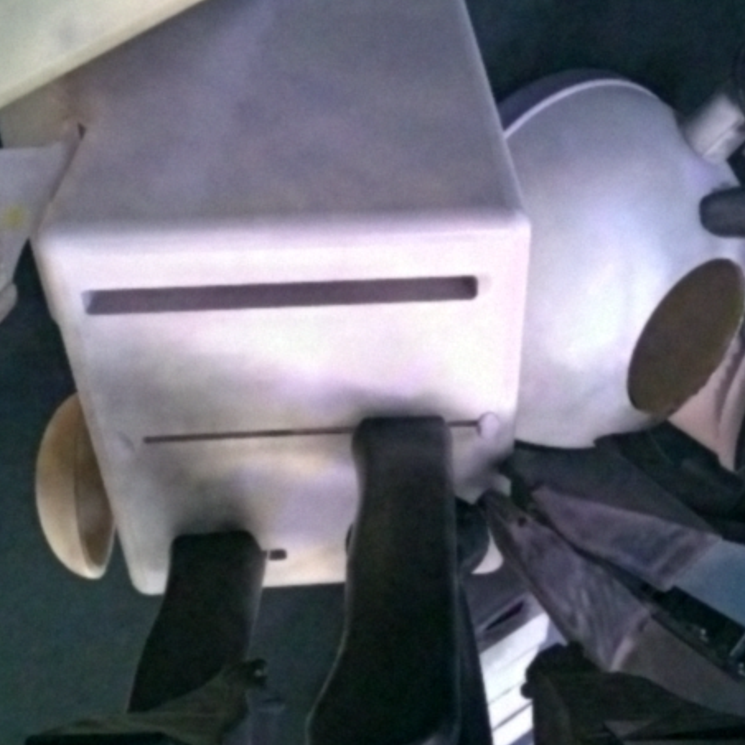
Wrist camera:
Operator: To line the hand up with the white kettle @ column 638, row 213, how far left or right, and how far up or down? Answer in inches.
Robot: Roughly 2.4 inches right and 1.2 inches up.
Operator: how should u move the fingers to reach the toy fork (side, height, depth)
Answer in inches.
Robot: Go 2.4 inches left, 1.7 inches up and 2.3 inches forward.
Operator: Does the TCP fall short of the white kettle @ column 638, row 213 after 5.1 inches along its heading? True or false?
Robot: true
Operator: How far is the spot at column 653, row 70 from the fingertips, broken down into sideways, up-down and forward-back? Answer in inches.
Robot: The spot at column 653, row 70 is 3.1 inches right, 2.8 inches up and 10.5 inches forward.
